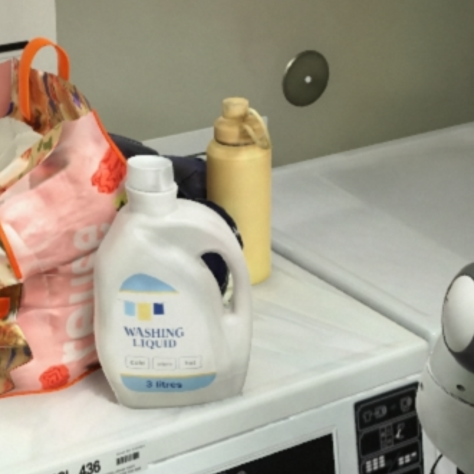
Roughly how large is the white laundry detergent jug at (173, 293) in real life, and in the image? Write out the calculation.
Physical span ≈ 26.9 cm
Edge pixels: (173, 188), (173, 407)
Apparent span = 407 − 188 = 219 px
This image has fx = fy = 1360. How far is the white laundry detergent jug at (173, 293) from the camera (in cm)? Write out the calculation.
Distance from the camera = focal length × physical span / apparent span = 1360 × 26.9 / 219 = 167.1 cm
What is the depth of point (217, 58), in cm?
239.1
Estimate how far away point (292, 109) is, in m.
2.514
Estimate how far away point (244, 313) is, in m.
1.626
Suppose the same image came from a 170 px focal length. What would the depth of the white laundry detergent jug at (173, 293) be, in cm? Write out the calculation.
Distance from the camera = focal length × physical span / apparent span = 170 × 26.9 / 219 = 20.9 cm
